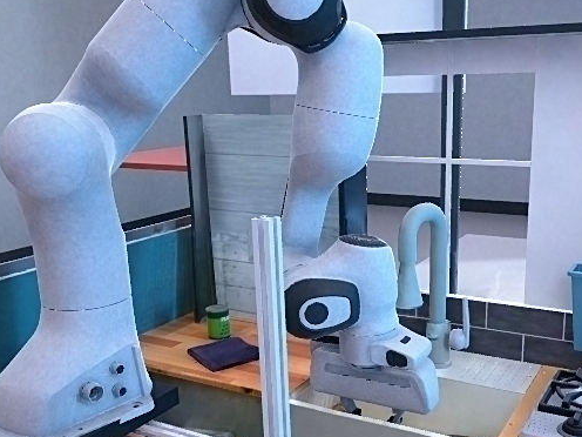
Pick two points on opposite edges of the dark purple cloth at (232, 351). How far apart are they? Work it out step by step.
Actual span ≈ 10.4 cm
Endpoints: (197, 361), (255, 346)
Span in pixels = √((255 − 197)² + (361 − 346)²) = 60 px
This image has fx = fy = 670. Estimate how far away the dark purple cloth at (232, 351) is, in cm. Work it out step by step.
Distance = focal length × actual span ÷ span in pixels = 670 × 10.4 ÷ 60 = 116.1 cm
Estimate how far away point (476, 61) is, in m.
1.040
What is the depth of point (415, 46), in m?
1.079
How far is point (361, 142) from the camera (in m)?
0.846
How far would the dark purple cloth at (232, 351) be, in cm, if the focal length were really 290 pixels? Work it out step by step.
Distance = focal length × actual span ÷ span in pixels = 290 × 10.4 ÷ 60 = 50.3 cm
